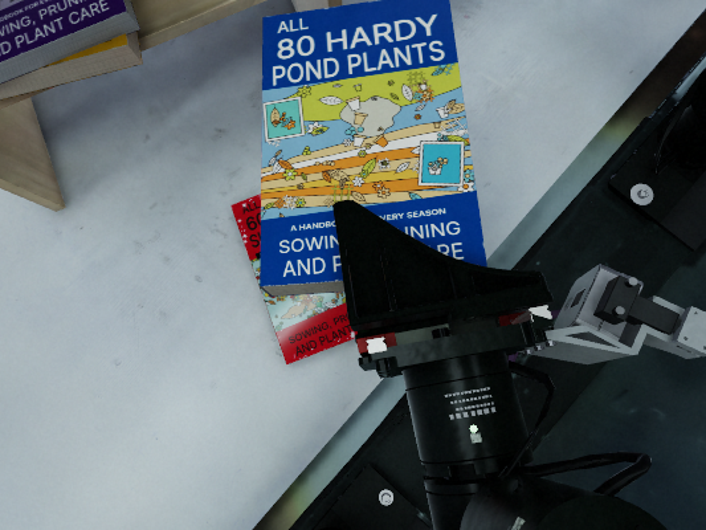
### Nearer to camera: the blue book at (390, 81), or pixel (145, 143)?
The closer one is the blue book at (390, 81).

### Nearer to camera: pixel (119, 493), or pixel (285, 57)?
The closer one is pixel (285, 57).

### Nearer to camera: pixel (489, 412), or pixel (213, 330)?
The closer one is pixel (489, 412).

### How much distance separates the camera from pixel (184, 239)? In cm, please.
Approximately 55.6 cm.

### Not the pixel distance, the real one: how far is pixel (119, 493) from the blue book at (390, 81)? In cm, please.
They're about 51.9 cm apart.

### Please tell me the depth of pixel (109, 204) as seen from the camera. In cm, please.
About 56.5 cm from the camera.

